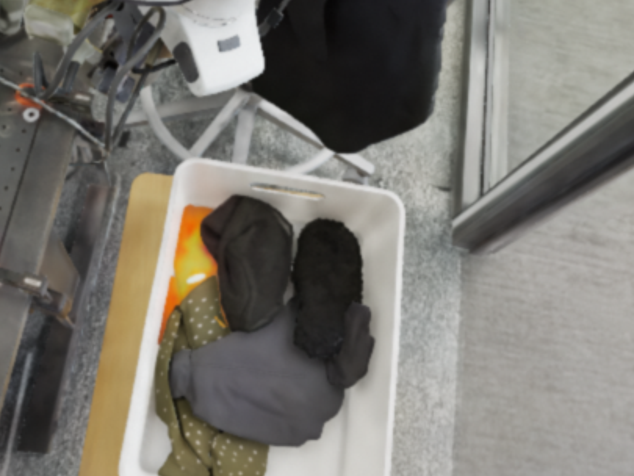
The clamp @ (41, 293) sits 77.9 cm from the camera.
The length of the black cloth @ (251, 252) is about 17.3 cm.
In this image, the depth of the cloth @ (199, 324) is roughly 90.5 cm.
